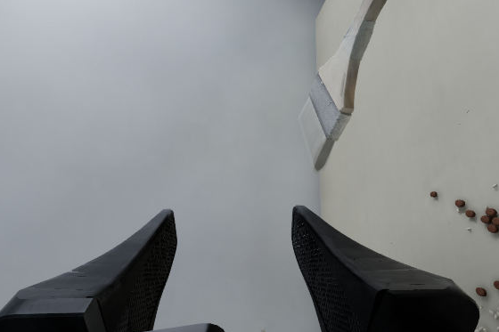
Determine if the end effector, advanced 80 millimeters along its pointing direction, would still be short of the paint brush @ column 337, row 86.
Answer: yes
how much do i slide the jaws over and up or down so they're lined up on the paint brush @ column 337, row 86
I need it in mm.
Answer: Translate 98 millimeters right and 63 millimeters up.
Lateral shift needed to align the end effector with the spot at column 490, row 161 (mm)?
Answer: It's 248 millimeters right.
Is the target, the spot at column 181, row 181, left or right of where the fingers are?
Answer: The answer is left.
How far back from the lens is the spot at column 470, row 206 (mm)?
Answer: It's about 236 millimeters away.
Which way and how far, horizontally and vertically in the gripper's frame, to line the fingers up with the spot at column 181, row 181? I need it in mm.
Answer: You'd move 111 millimeters left and 150 millimeters down.
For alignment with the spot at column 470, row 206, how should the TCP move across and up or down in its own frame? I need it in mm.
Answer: You'd move 240 millimeters right and 51 millimeters down.
